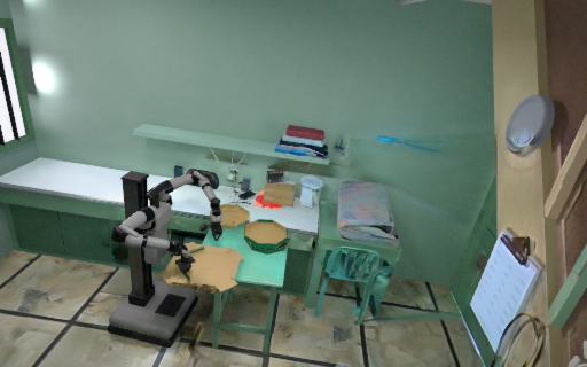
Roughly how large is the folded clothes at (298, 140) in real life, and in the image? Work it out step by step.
Actual span ≈ 37.8 cm
Edges: (281, 138), (326, 144)
Span in the image = √((326 − 281)² + (144 − 138)²) = 45 px
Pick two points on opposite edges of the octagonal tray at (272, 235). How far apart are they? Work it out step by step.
Actual span ≈ 32.6 cm
Edges: (244, 233), (287, 233)
Span in the image = 287 − 244 = 43 px
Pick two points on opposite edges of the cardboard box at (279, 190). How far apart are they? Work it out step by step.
Actual span ≈ 26.0 cm
Edges: (264, 188), (294, 192)
Span in the image = √((294 − 264)² + (192 − 188)²) = 30 px
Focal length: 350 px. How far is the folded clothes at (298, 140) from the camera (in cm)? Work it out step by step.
Depth = focal length × actual span ÷ span in the image = 350 × 37.8 ÷ 45 = 294.0 cm
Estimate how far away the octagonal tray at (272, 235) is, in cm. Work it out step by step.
Depth = focal length × actual span ÷ span in the image = 350 × 32.6 ÷ 43 = 265.3 cm
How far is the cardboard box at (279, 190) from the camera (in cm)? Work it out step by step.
Depth = focal length × actual span ÷ span in the image = 350 × 26.0 ÷ 30 = 303.3 cm
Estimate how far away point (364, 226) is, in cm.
264.9
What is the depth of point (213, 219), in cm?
234.2
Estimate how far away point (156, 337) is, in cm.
247.0
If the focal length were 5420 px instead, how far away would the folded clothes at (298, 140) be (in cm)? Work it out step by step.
Depth = focal length × actual span ÷ span in the image = 5420 × 37.8 ÷ 45 = 4552.8 cm
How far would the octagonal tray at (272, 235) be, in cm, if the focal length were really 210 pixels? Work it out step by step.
Depth = focal length × actual span ÷ span in the image = 210 × 32.6 ÷ 43 = 159.2 cm
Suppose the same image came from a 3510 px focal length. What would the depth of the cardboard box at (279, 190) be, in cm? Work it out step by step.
Depth = focal length × actual span ÷ span in the image = 3510 × 26.0 ÷ 30 = 3042.0 cm
